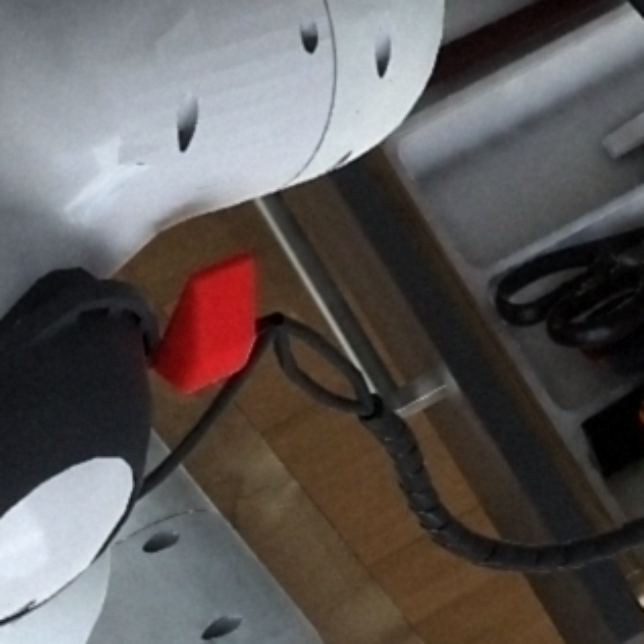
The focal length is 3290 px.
Input: Determine whether point [149, 420] is positioned farther from the camera than point [229, 414]. (yes/no)
Output: No
Input: Find out if point [514, 82] is farther than 0.72 metres from the camera
(yes/no)
Output: Yes
Input: Of the two, point [106, 486] and point [528, 265], which one is farther back?
Output: point [528, 265]
Input: What depth would a depth sensor at the camera report for point [638, 602] (m)?
Output: 1.6
Input: For this image, determine the depth of point [496, 204]. Use m.
Output: 1.8
